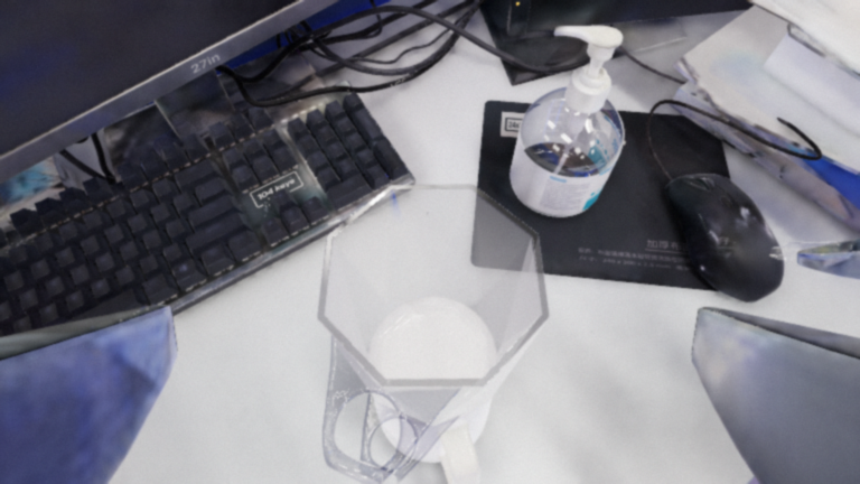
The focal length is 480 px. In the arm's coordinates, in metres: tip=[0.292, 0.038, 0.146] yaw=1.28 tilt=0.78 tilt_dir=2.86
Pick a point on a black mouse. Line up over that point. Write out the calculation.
Black mouse: pixel (713, 211)
Going straight down, the gripper lands at: (433, 417)
Error right in the image ≈ 0.235 m
Error up in the image ≈ 0.196 m
Image right, in the arm's axes = (cos(yaw), sin(yaw)) = (cos(1.28), sin(1.28)) = (0.287, 0.958)
Image up, in the arm's axes = (-sin(yaw), cos(yaw)) = (-0.958, 0.287)
Move = error right · image right + error up · image up = 0.235 · (0.287, 0.958) + 0.196 · (-0.958, 0.287) = (-0.120, 0.281) m
New position = tip + move = (0.292, 0.038) + (-0.120, 0.281) = (0.172, 0.319) m
Length of the move = √((-0.120)² + 0.281²) = 0.306 m
Lined up before the move (within 0.02 m)? 0.306 ≥ 0.02, so no
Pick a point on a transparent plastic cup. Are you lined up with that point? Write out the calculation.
Transparent plastic cup: pixel (417, 314)
Going straight down, the gripper lands at: (433, 417)
Error right in the image ≈ -0.009 m
Error up in the image ≈ 0.071 m
Image right, in the arm's axes = (cos(yaw), sin(yaw)) = (cos(1.28), sin(1.28)) = (0.287, 0.958)
Image up, in the arm's axes = (-sin(yaw), cos(yaw)) = (-0.958, 0.287)
Move = error right · image right + error up · image up = -0.009 · (0.287, 0.958) + 0.071 · (-0.958, 0.287) = (-0.071, 0.012) m
New position = tip + move = (0.292, 0.038) + (-0.071, 0.012) = (0.221, 0.050) m
Length of the move = √((-0.071)² + 0.012²) = 0.072 m
Lined up (within 0.02 m)? 0.072 ≥ 0.02, so no
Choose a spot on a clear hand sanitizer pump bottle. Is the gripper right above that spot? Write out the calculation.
Clear hand sanitizer pump bottle: pixel (562, 168)
Going straight down, the gripper lands at: (433, 417)
Error right in the image ≈ 0.103 m
Error up in the image ≈ 0.214 m
Image right, in the arm's axes = (cos(yaw), sin(yaw)) = (cos(1.28), sin(1.28)) = (0.287, 0.958)
Image up, in the arm's axes = (-sin(yaw), cos(yaw)) = (-0.958, 0.287)
Move = error right · image right + error up · image up = 0.103 · (0.287, 0.958) + 0.214 · (-0.958, 0.287) = (-0.175, 0.160) m
New position = tip + move = (0.292, 0.038) + (-0.175, 0.160) = (0.117, 0.198) m
Length of the move = √((-0.175)² + 0.160²) = 0.237 m
Lined up (within 0.02 m)? 0.237 ≥ 0.02, so no
